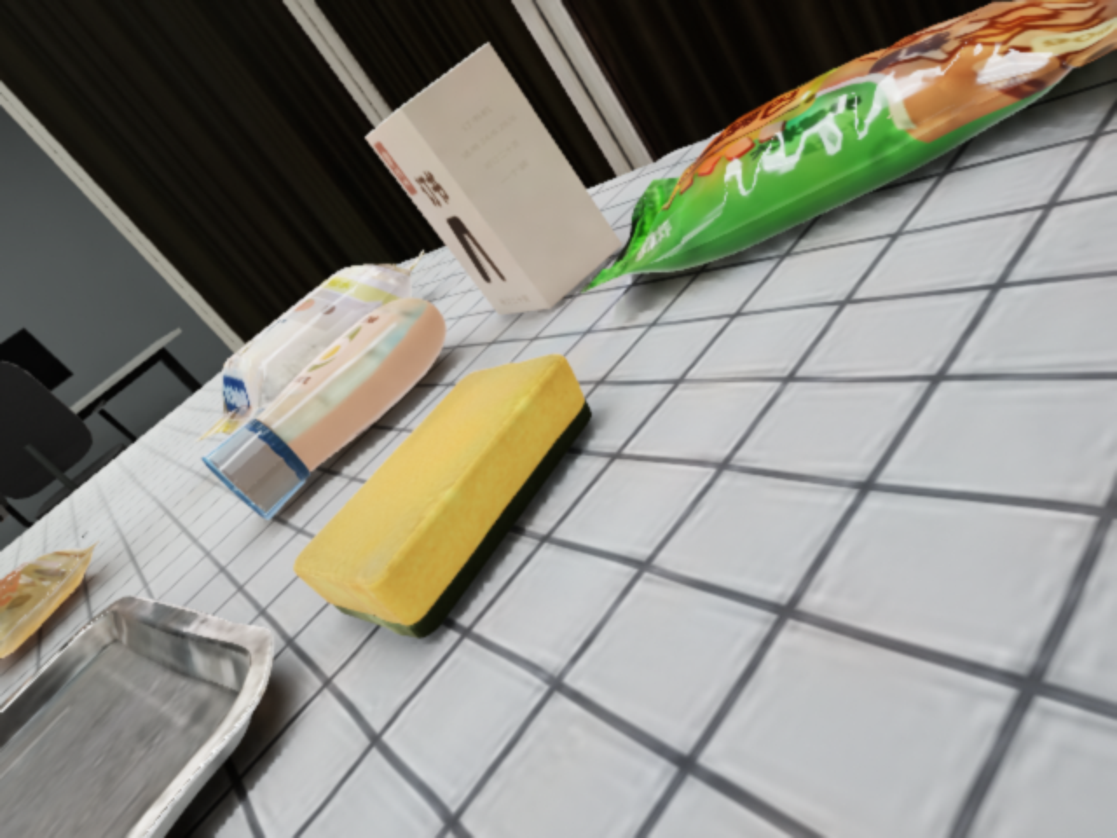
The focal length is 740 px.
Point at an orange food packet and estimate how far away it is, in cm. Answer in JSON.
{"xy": [21, 590], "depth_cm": 53.4}
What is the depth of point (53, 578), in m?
0.547
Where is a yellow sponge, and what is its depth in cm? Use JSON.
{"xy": [376, 557], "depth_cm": 22.4}
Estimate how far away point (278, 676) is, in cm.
27.2
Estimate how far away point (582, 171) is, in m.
1.131
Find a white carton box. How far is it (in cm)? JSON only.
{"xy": [473, 164], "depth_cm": 39.0}
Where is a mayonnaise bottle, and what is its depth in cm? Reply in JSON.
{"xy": [330, 405], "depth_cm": 40.9}
